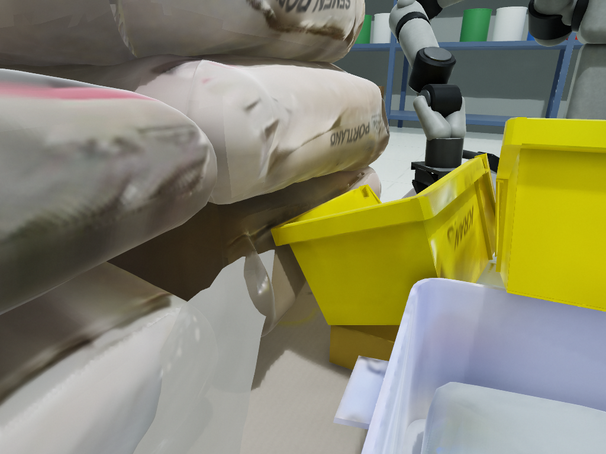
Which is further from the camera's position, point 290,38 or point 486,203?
point 486,203

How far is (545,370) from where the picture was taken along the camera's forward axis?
32.5 cm

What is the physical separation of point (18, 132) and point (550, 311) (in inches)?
14.22

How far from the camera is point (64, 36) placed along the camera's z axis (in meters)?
0.330

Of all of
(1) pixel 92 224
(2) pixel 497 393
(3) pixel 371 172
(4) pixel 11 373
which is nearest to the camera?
(1) pixel 92 224

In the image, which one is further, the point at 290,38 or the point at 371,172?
the point at 371,172

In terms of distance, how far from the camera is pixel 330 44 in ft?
1.655

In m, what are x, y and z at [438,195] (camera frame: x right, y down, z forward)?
(0.113, -0.026, 0.334)

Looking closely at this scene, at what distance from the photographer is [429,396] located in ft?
1.203

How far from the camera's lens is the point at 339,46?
0.530 meters

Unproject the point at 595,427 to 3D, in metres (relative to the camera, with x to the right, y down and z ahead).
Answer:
(0.199, 0.137, 0.273)

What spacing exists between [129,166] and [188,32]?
166mm

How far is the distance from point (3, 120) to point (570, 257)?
1.115ft

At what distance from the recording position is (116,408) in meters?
0.247

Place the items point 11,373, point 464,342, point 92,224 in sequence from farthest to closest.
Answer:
point 464,342
point 11,373
point 92,224

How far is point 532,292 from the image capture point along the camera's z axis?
0.288 meters

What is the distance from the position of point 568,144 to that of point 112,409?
0.335 meters

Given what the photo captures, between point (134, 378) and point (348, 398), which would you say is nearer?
point (348, 398)

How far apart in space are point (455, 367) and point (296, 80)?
12.34 inches

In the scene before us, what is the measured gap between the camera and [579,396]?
1.059 feet

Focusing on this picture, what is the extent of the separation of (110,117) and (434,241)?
0.265 metres

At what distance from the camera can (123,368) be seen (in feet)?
0.848

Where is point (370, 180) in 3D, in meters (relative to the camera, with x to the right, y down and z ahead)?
(0.104, -0.071, 0.614)
